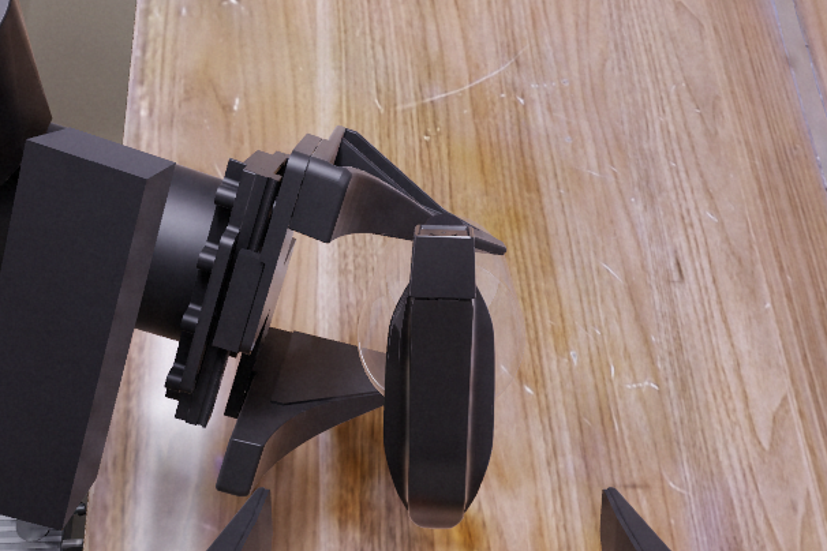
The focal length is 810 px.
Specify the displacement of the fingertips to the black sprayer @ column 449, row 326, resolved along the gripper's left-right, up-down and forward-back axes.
right: 0.3 centimeters, up: 3.7 centimeters, forward: 2.2 centimeters
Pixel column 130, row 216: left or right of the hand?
left
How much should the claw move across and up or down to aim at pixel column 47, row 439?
left: 9.0 centimeters, up: 1.3 centimeters
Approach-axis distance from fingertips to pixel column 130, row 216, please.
0.8 centimeters
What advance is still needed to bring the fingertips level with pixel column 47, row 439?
1.0 centimeters
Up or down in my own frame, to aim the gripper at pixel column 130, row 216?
up
